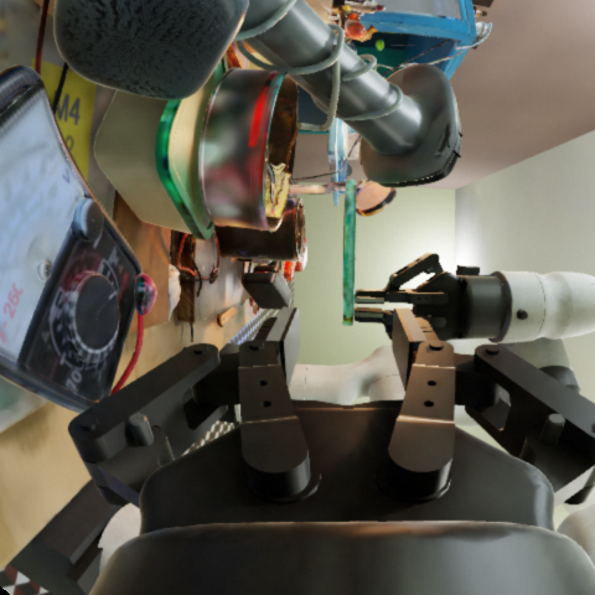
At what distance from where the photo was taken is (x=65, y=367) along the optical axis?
0.486 ft

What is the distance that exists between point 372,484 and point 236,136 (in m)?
0.218

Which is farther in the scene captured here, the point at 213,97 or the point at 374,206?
the point at 374,206

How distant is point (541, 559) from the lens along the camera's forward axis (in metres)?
0.021

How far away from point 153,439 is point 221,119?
0.205 m

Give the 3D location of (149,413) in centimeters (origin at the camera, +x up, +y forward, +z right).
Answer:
(-3.2, 8.4, -4.0)

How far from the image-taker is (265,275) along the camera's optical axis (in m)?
0.631

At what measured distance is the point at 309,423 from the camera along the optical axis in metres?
0.080

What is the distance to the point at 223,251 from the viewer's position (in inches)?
19.76

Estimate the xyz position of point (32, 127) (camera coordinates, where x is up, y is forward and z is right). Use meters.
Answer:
(0.060, 0.101, -0.113)

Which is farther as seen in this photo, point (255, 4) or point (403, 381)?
point (255, 4)

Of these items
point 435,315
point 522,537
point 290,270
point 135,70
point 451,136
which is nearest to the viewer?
point 522,537

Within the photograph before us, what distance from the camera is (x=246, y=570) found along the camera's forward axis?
0.023m

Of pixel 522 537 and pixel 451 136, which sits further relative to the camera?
pixel 451 136

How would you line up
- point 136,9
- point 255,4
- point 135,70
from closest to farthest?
point 136,9
point 135,70
point 255,4

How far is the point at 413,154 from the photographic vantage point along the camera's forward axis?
33.5 cm

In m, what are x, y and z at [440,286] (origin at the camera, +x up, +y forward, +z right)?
(0.008, 0.356, 0.156)

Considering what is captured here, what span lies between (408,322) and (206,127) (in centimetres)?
18.5

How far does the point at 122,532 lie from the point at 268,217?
34.4cm

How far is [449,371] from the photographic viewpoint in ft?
0.279

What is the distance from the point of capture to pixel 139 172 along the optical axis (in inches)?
7.60

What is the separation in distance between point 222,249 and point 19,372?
0.399m

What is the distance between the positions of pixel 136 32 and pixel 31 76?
5.4 cm
